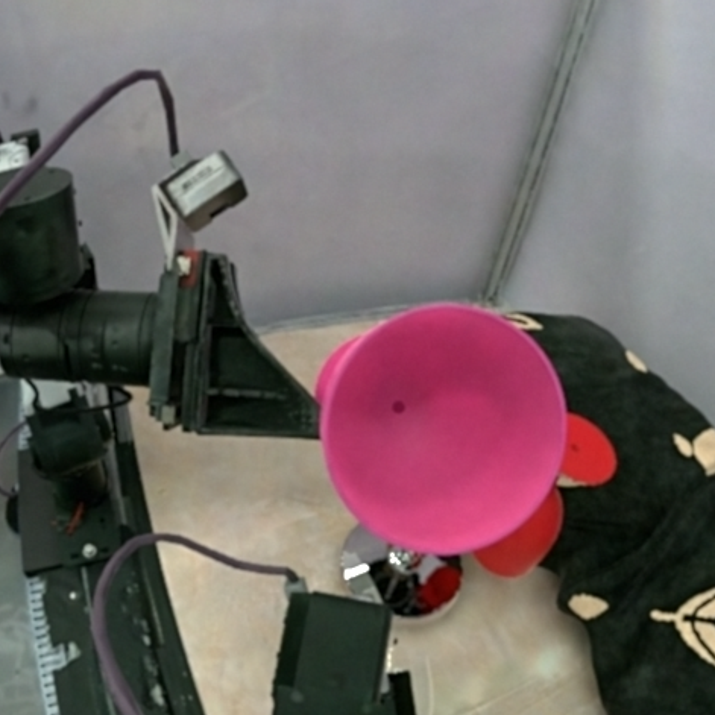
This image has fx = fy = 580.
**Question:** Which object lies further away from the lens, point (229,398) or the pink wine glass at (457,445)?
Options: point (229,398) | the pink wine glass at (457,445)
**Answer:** point (229,398)

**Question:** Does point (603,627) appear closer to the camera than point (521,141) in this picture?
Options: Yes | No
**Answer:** Yes

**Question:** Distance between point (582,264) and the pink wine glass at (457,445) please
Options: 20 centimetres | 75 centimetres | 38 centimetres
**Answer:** 75 centimetres

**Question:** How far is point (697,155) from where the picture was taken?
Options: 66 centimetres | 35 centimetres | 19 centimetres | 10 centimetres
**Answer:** 66 centimetres

